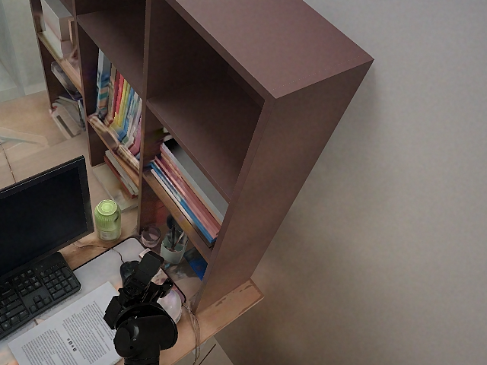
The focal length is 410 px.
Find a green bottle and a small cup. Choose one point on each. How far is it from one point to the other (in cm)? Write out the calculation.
Green bottle: pixel (106, 233), depth ≈ 131.0 cm
Small cup: pixel (151, 233), depth ≈ 140.3 cm
Offset in the image plane ≈ 12.5 cm
Depth offset = 140.3 - 131.0 = 9.3 cm
Total distance = √(offset in the image plane² + depth offset²) = √(12.5² + 9.3²) = 15.6 cm
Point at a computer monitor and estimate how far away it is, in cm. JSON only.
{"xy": [30, 206], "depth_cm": 102.7}
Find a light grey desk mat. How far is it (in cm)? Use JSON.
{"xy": [94, 267], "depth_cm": 130.0}
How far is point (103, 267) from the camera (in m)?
1.306
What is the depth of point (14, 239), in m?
1.075
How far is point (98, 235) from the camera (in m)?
1.341
